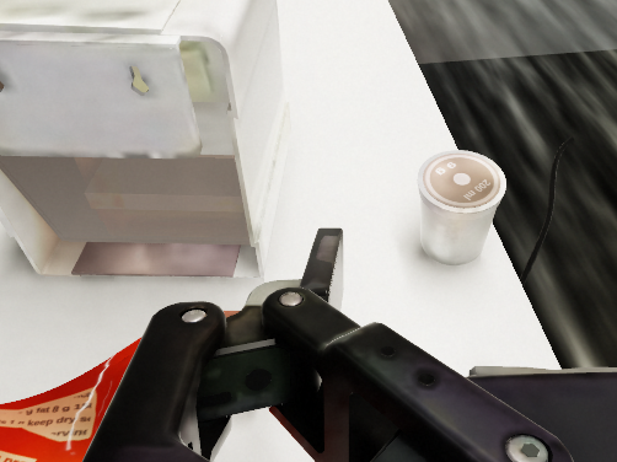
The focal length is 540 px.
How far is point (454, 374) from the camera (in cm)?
8.4
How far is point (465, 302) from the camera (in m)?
0.275
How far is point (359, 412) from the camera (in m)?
0.092
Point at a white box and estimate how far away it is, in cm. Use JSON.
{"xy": [44, 80], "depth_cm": 19.2}
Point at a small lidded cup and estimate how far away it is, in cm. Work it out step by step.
Position in the image: (450, 184)
Edge pixels: (432, 258), (472, 152)
Size in the image = sqrt((472 - 432)^2 + (258 - 152)^2) = 113 px
True size ≈ 6.1 cm
Distance from the camera = focal length * true size / size in the image = 540 * 6.1 / 113 = 29.2 cm
